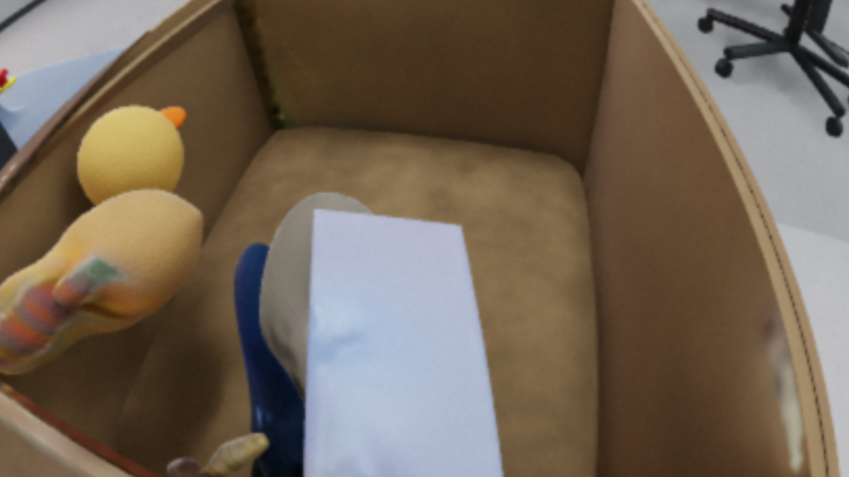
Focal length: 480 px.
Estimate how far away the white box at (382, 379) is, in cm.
16.4
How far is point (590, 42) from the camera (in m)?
0.368
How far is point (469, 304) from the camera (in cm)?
17.2
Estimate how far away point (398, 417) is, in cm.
15.0
